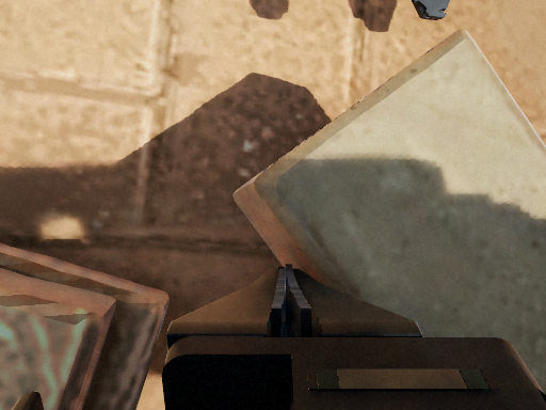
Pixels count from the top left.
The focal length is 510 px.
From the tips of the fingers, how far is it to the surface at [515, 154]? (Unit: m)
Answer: 0.093 metres
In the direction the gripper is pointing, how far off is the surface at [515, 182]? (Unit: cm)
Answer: 0.9 centimetres
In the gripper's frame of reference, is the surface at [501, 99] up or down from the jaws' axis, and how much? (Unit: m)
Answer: 0.061 metres up
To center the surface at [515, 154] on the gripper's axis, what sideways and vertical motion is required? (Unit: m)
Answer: 0.081 metres to the right; 0.044 metres up
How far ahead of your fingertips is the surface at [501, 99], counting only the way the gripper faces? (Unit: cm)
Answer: 2.2 centimetres
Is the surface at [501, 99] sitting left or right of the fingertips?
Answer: right
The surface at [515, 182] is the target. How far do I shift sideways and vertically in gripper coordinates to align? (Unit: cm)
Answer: 8.0 centimetres to the right; 3.5 centimetres up
